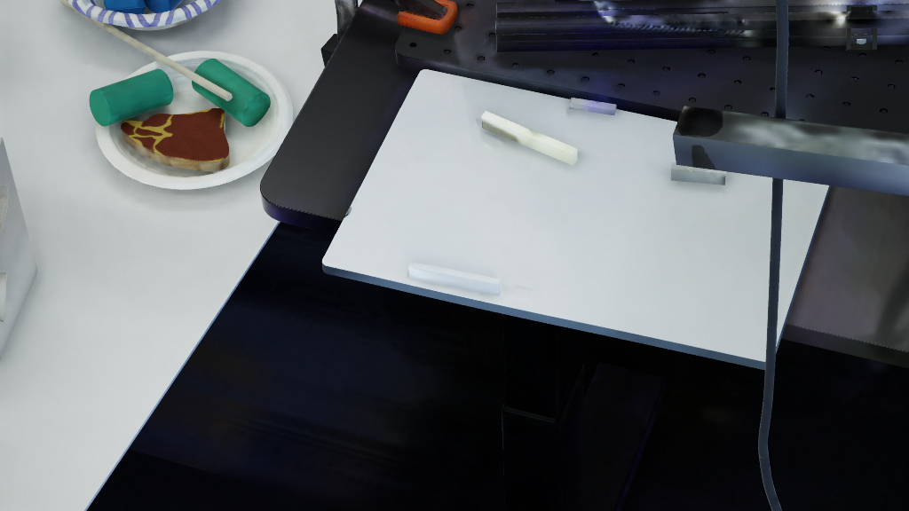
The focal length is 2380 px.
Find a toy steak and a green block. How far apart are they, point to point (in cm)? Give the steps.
Toy steak: pixel (195, 140), depth ≈ 182.9 cm
Green block: pixel (106, 101), depth ≈ 182.6 cm
Offset across the image ≈ 7.5 cm
Depth offset = 182.9 - 182.6 = 0.3 cm
Straight-line distance = √(offset across the image² + depth offset²) = √(7.5² + 0.3²) = 7.5 cm
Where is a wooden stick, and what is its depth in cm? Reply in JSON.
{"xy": [207, 82], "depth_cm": 185.0}
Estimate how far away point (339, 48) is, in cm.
170.0
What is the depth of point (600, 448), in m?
2.472
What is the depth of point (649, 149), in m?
1.607
